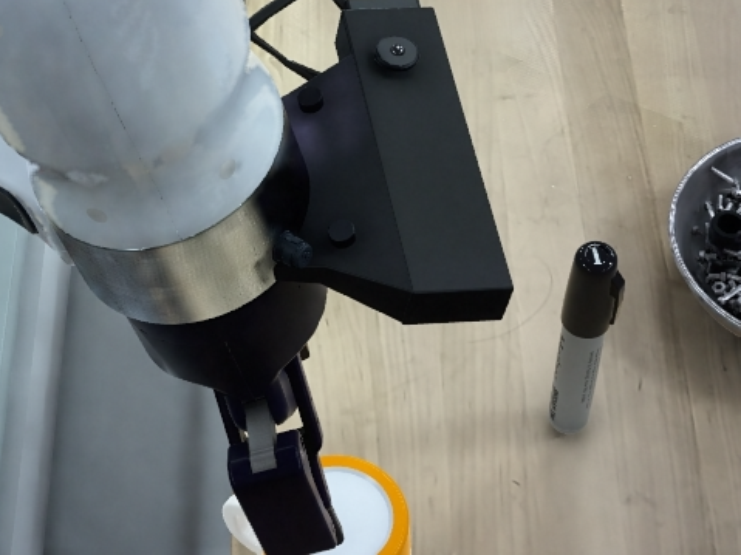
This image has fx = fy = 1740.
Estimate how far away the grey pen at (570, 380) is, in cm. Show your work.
Physical size ≈ 2.0 cm
Edge pixels: (553, 377), (595, 385)
Size in the image = sqrt((595 - 553)^2 + (385 - 377)^2) = 43 px
Depth = focal length * physical size / size in the image = 1740 * 2.0 / 43 = 80.9 cm
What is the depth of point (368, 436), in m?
0.898
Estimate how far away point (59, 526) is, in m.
1.055
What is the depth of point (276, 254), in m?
0.580
